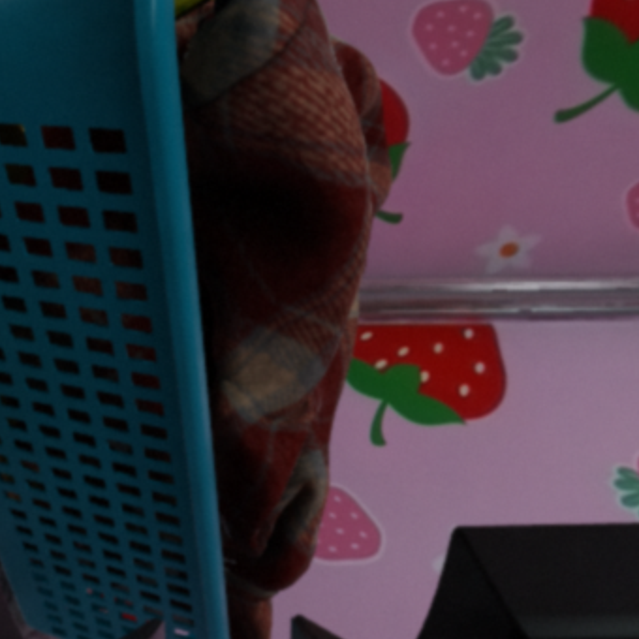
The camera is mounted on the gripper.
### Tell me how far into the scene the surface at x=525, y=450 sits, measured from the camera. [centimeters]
58.1 cm

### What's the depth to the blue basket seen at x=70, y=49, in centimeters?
12.1 cm

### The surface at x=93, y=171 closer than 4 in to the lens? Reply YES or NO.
NO

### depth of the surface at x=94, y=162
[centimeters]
13.5 cm

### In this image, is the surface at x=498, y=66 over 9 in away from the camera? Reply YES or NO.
YES

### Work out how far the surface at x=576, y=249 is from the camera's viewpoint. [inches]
26.7 in

